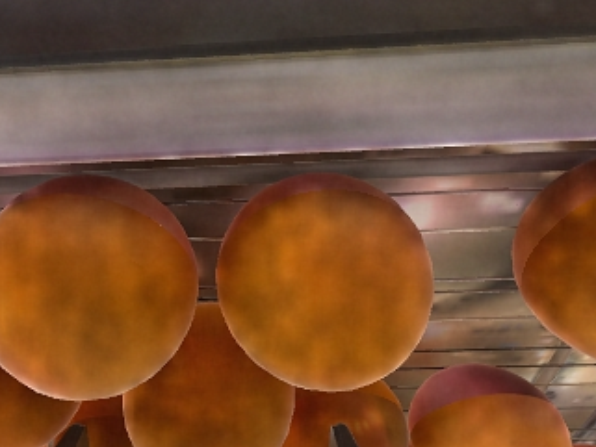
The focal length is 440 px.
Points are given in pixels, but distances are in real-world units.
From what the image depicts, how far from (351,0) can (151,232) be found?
2.34 inches

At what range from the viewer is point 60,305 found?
0.189 ft

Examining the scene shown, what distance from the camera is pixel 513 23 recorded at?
9.3 centimetres

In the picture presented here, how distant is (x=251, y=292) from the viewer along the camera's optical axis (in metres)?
0.068

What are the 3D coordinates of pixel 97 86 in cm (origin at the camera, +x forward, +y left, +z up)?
(4.8, 2.4, 1.6)

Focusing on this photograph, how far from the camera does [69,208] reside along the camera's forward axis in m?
0.062

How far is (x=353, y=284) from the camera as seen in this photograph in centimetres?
6.5

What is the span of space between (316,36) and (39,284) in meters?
0.069

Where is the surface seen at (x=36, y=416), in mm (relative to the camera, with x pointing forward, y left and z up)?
(82, 52, -38)

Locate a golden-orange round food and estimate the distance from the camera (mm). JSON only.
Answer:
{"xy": [517, 438], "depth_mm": 113}

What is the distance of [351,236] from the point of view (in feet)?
0.216

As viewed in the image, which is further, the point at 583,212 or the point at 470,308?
the point at 470,308

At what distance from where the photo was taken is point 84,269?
0.059m

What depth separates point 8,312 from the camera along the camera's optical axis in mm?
58

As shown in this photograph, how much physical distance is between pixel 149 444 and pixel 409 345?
0.177 ft

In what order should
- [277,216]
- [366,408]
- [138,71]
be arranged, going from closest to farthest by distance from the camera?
1. [138,71]
2. [277,216]
3. [366,408]

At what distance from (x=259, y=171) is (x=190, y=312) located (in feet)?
0.101

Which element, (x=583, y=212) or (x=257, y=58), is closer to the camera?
(x=257, y=58)
